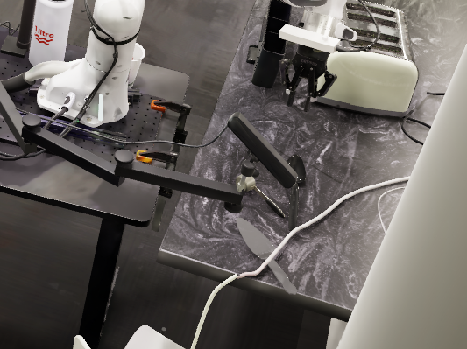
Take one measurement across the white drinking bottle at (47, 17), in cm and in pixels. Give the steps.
True span ≈ 9.0 cm
Opposite edges: (34, 16), (69, 21)
Span in pixels = √((69 − 34)² + (21 − 16)²) = 35 px
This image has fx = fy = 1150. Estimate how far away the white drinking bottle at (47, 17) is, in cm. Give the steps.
Depth = focal length × true span ÷ span in pixels = 1150 × 9.0 ÷ 35 = 295.7 cm
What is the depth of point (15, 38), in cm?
305.4
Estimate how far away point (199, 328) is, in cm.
250.5
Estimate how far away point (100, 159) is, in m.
2.210
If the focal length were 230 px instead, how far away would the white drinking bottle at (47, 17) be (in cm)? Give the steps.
Depth = focal length × true span ÷ span in pixels = 230 × 9.0 ÷ 35 = 59.1 cm
